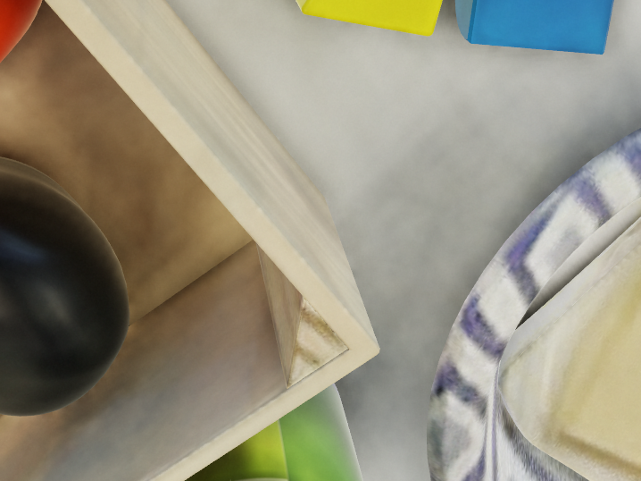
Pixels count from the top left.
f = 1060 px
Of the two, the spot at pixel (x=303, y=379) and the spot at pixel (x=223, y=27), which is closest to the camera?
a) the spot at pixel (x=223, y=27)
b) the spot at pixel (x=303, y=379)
b
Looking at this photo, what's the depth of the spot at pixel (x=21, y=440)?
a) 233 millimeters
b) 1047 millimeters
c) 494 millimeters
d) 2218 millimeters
a
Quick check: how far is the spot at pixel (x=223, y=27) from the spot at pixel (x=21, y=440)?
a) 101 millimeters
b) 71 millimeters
a
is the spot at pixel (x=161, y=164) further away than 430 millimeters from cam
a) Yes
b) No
b
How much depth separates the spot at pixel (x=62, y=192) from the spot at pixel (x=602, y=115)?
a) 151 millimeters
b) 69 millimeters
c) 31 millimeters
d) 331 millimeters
c
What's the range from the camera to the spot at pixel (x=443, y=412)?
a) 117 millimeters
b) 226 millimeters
b
